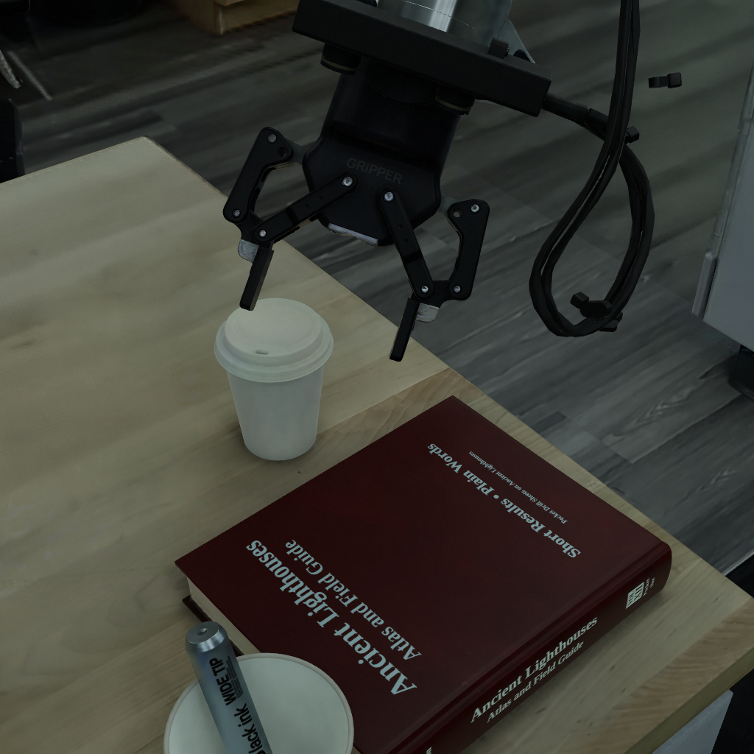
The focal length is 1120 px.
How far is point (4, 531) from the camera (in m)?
0.763
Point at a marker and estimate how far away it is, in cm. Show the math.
Pixel: (223, 705)
Edges: (205, 700), (246, 684)
Apparent size = sqrt((246 - 205)^2 + (700 - 684)^2) = 44 px
True size: about 2.1 cm
Depth = focal length * true size / apparent size = 1120 * 2.1 / 44 = 53.5 cm
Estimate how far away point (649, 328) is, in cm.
238.4
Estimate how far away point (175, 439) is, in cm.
83.4
